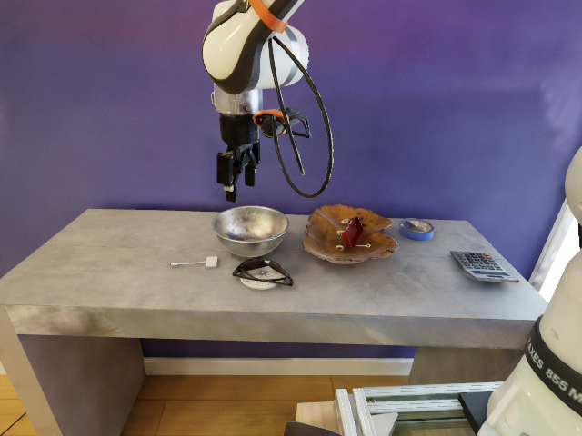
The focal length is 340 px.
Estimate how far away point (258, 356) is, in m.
1.396
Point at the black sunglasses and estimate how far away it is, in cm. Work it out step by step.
Location: (254, 264)
Opposite edges: (238, 266), (288, 274)
Span in pixels = √((288 - 238)² + (274 - 266)²) = 51 px
Actual span ≈ 11.4 cm
Distance from the camera = focal length · actual span / span in pixels = 340 · 11.4 / 51 = 76.0 cm
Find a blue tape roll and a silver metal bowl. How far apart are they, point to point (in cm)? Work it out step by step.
Blue tape roll: pixel (414, 236), depth ≈ 95.9 cm
Silver metal bowl: pixel (250, 233), depth ≈ 94.8 cm
Difference in the image plane ≈ 45.8 cm
Depth difference = 95.9 - 94.8 = 1.1 cm
Distance = √(difference in the image plane² + depth difference²) = √(45.8² + 1.1²) = 45.8 cm
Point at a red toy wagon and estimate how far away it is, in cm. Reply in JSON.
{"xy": [349, 238], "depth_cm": 89.6}
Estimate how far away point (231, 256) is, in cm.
86.0
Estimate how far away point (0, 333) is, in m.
0.719
